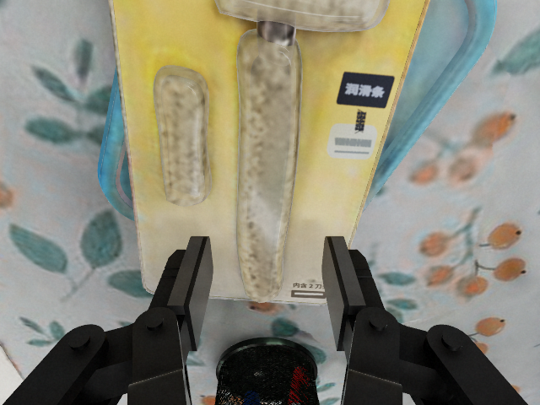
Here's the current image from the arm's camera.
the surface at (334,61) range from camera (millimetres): 118
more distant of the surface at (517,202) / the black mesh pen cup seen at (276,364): black mesh pen cup seen at (276,364)
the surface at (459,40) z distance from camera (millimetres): 120
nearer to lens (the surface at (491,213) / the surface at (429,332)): surface at (429,332)
